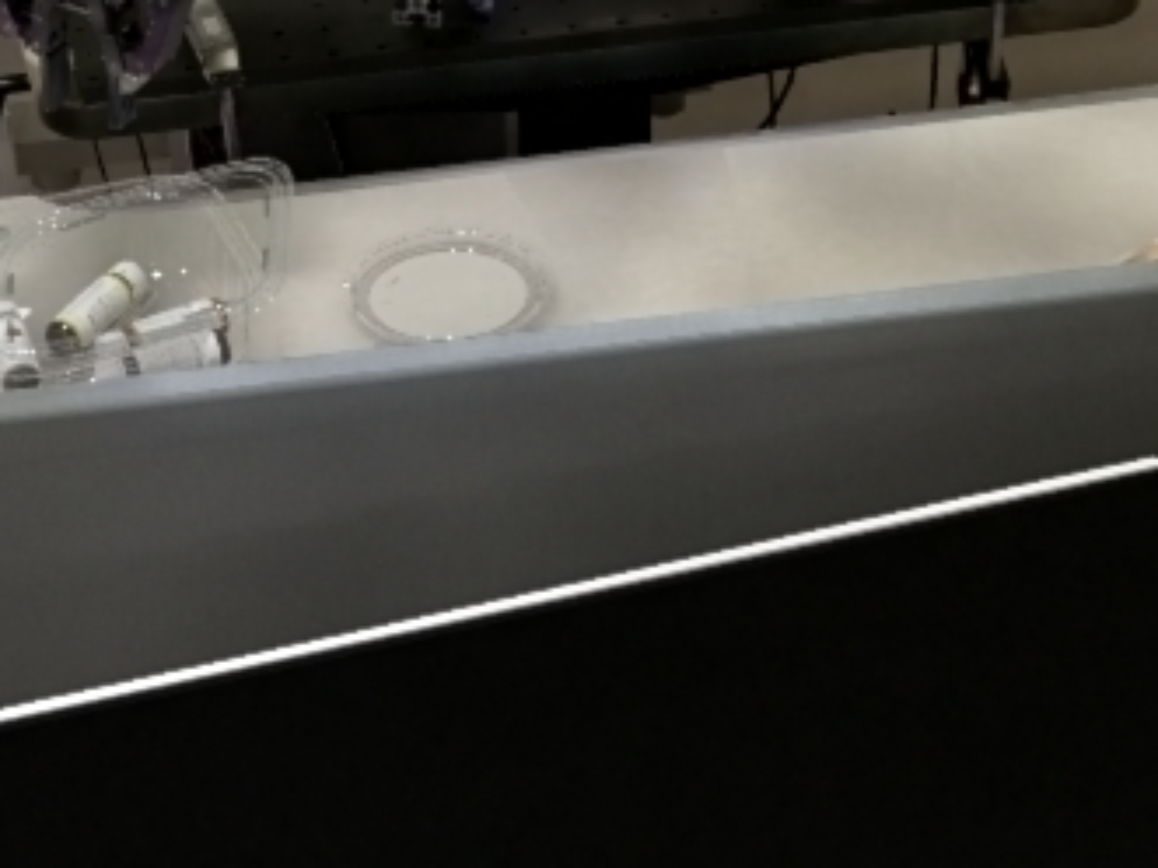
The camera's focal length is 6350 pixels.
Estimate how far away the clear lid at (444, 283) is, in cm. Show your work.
True size ≈ 12.5 cm
Endpoints: (343, 295), (552, 271)
Apparent size = √((552 - 343)² + (295 - 271)²) = 210 px
Distance from the camera = focal length × true size / apparent size = 6350 × 12.5 / 210 = 378.0 cm
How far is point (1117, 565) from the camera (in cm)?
276.8
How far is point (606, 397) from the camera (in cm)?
301.4
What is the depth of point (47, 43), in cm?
365.1
